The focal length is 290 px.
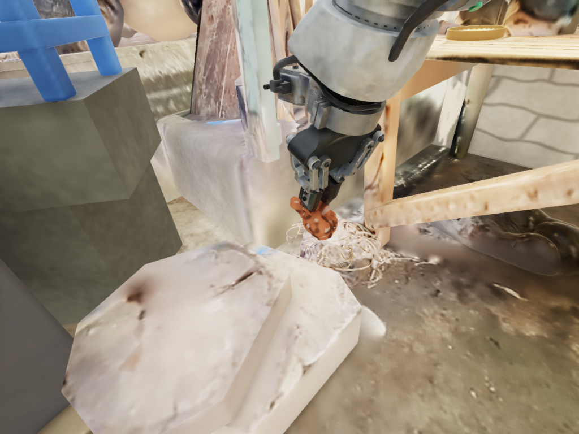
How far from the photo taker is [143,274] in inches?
15.93

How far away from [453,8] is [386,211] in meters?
0.419

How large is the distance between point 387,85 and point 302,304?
310 mm

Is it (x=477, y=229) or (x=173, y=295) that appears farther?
(x=477, y=229)

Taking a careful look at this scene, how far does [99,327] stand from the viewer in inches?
13.41

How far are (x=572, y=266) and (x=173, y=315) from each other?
64.0 cm

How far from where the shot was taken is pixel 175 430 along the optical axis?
0.256 metres

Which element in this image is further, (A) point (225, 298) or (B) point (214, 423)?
(A) point (225, 298)

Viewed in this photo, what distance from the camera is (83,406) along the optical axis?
272mm

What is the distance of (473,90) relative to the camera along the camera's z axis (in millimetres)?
795

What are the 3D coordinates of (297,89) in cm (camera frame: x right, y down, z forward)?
(0.7, -10.9, 24.9)

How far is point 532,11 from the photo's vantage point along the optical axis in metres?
0.417

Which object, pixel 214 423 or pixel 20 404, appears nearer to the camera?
pixel 214 423

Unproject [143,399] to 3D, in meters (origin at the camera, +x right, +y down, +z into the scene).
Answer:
(-0.137, 0.172, 0.273)

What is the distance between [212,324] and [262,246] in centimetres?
20.1

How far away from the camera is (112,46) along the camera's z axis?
390 millimetres

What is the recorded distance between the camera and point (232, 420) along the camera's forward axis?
0.297m
